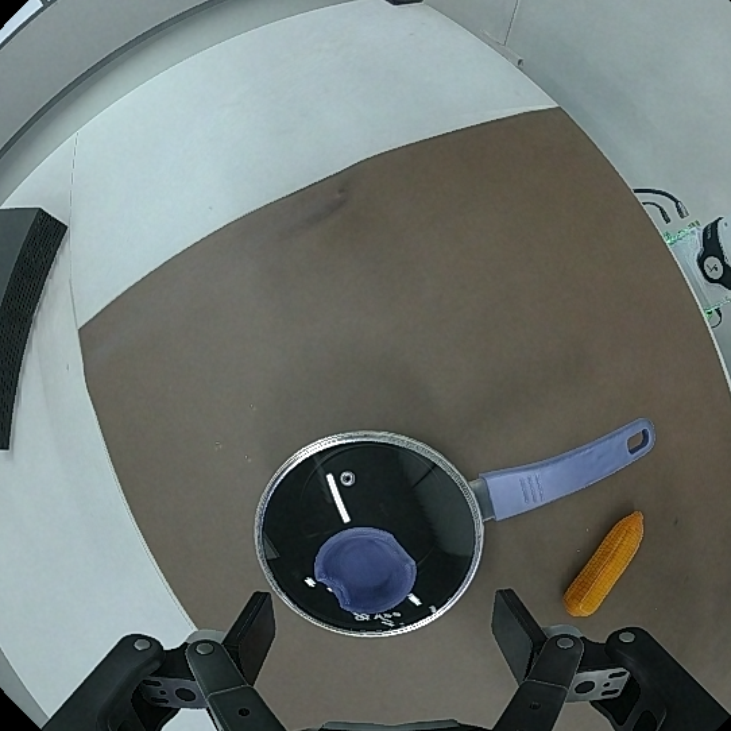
viewer distance to the corn at <626, 536> = 266mm
distance camera to the blue pot at <556, 478> = 227mm
lens-to-point <26, 337> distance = 360mm
distance from camera to the clear glass lid at <366, 525> = 214mm
point <714, 232> range from camera = 303mm
more remote of point <700, 293> and point <507, 537> = point <700, 293>
the corn at <626, 536> → the dark grey box at <15, 238> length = 909mm
depth at point <550, 294> = 338mm
